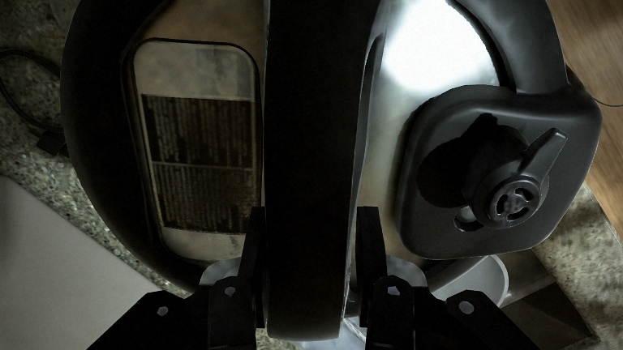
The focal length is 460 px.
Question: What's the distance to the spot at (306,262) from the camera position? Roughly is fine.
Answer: Roughly 0.15 m from the viewpoint.

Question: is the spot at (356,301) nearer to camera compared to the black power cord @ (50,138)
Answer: Yes

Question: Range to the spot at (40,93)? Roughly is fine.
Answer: The spot at (40,93) sits about 0.50 m away.

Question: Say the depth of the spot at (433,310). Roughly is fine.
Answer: Maybe 0.13 m.

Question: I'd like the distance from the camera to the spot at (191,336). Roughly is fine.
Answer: Close to 0.12 m.

